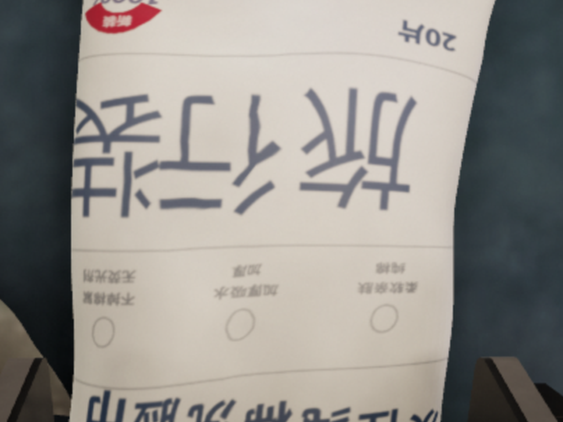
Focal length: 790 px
1. Check the distance from my fingertips to point x=131, y=133. Measure in mm.
60
2. Check the distance from my fingertips to point x=533, y=91. Measure in mm.
112
3. Check the distance from my fingertips to point x=491, y=316. Measure in mm.
78
